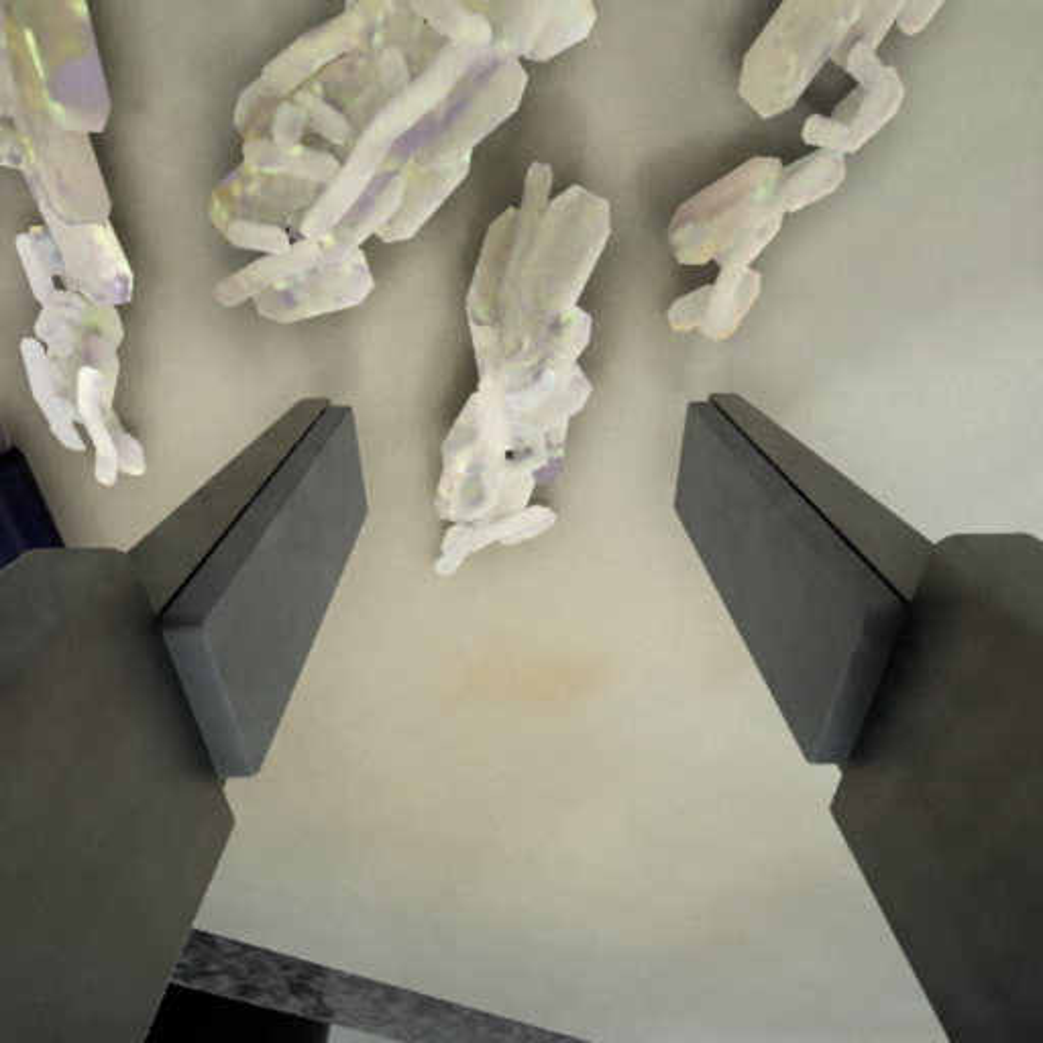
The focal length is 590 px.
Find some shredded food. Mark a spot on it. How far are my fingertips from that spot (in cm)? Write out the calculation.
Where the fingertips would meet: pixel (521, 458), depth ≈ 8.9 cm
Shredded food: pixel (532, 381), depth ≈ 9.1 cm
Ahead = object depth - fingertip depth = 9.1 - 8.9 = 0.2 cm
Right of the fingertips ≈ 0.2 cm
Down from the fingertips ≈ -1.2 cm
Distance = sqrt(ahead^2 + right^2 + down^2) = sqrt(0.2^2 + 0.2^2 + (-1.2)^2) = 1.2 cm
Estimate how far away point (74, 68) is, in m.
0.07
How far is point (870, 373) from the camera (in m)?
0.10
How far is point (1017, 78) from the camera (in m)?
0.08
